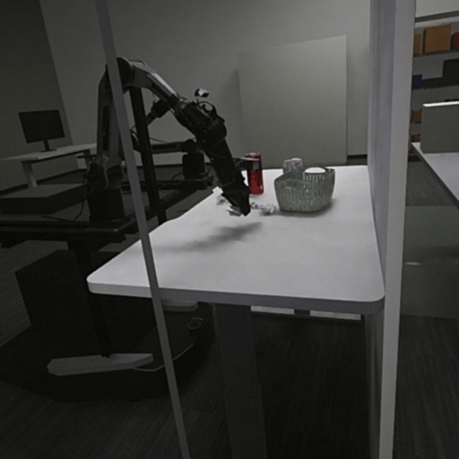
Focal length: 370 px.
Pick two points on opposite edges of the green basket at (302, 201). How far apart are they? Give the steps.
Physical size ≈ 19.0 cm
Edge pixels: (274, 188), (334, 188)
Size in the image = 334 - 274 = 60 px
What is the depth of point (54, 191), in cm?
146.7
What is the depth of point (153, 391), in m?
1.37
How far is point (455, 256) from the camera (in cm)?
235.5
